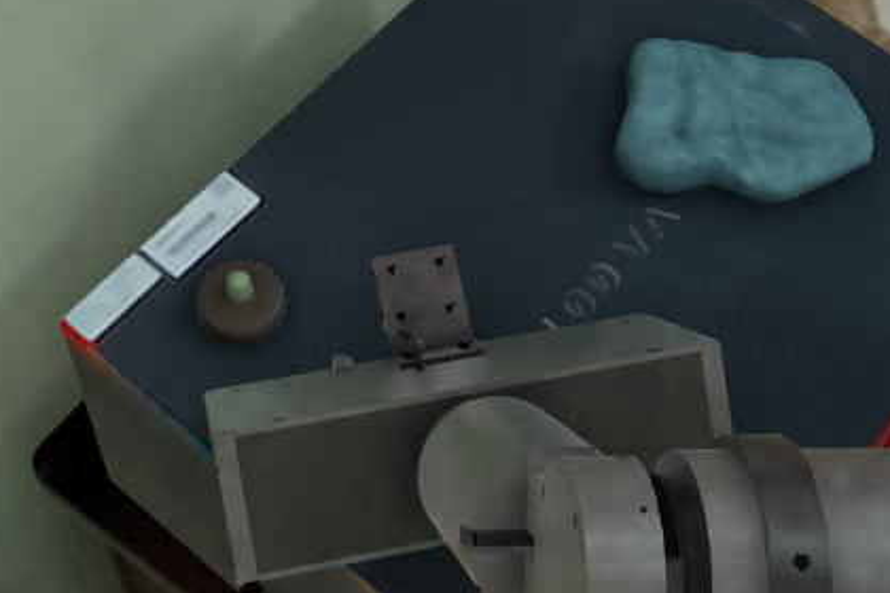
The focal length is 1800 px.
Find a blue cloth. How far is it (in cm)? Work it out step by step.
Pixel: (679, 128)
Endpoints: (625, 112), (872, 150)
Apparent span = √((872 − 625)² + (150 − 112)²) = 250 px
Actual span ≈ 11.0 cm
Distance from the camera = focal length × actual span / apparent span = 1800 × 11.0 / 250 = 79.2 cm
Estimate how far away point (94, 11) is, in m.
0.724
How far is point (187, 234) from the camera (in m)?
0.742
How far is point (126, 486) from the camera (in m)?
0.841
